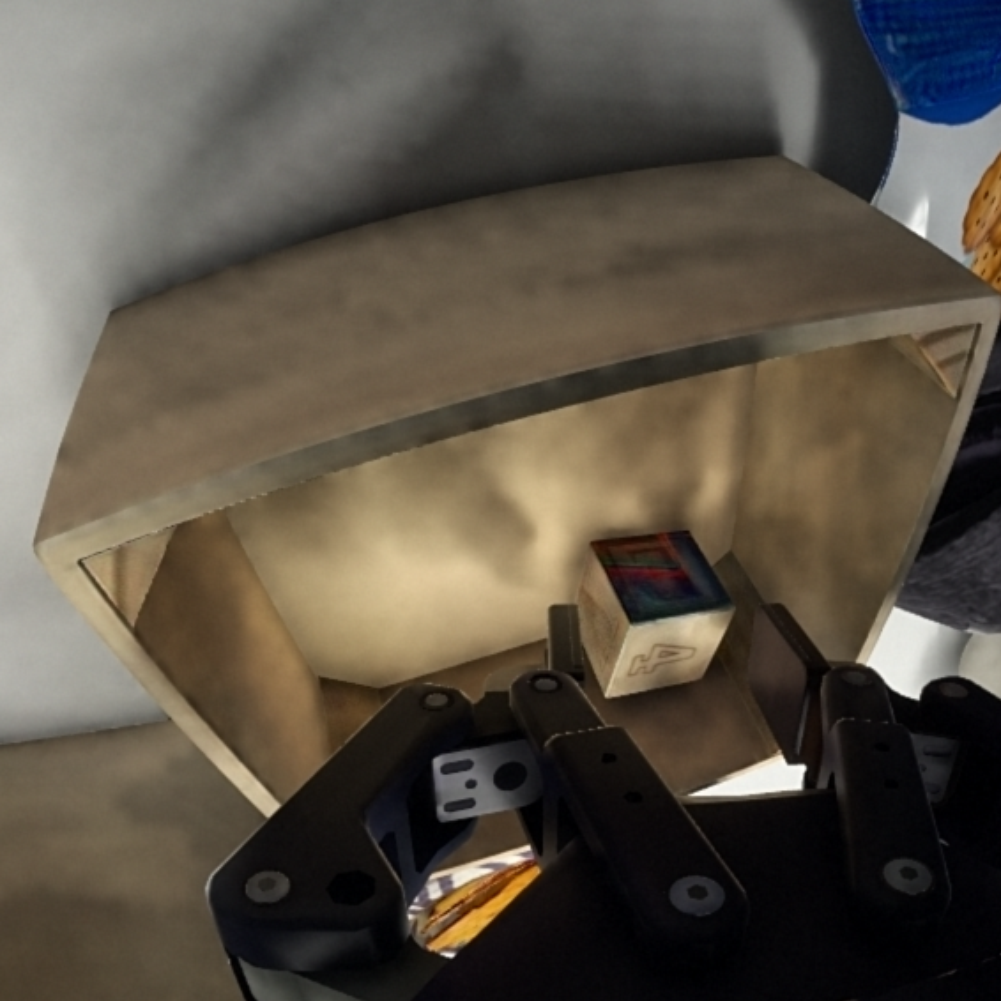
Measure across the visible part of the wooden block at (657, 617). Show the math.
Actual span: about 4.0 cm
Edge pixels: (641, 535), (670, 684)
Span in the image = sqrt((670 - 641)^2 + (684 - 535)^2) = 152 px
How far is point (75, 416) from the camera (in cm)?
8.4
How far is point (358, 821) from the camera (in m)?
0.09
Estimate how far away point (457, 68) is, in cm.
9.5
